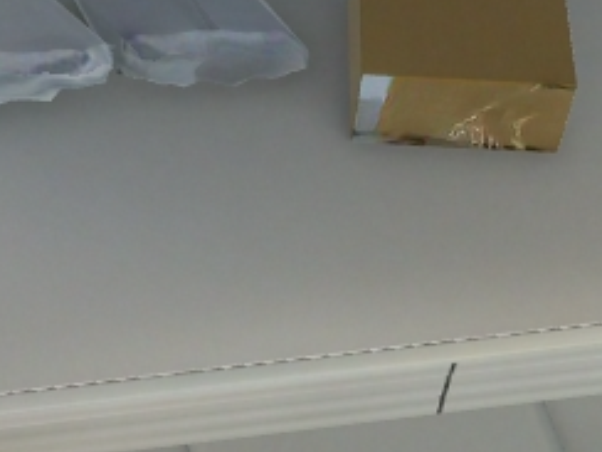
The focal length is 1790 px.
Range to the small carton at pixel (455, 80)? 96.8 centimeters
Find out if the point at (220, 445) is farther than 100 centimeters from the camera yes
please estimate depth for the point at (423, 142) 100.4 centimeters
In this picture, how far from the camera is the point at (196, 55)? 99.7 centimeters
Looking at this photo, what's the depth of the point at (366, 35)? 98.3 centimeters
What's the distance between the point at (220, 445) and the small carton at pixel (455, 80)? 54.3 centimeters
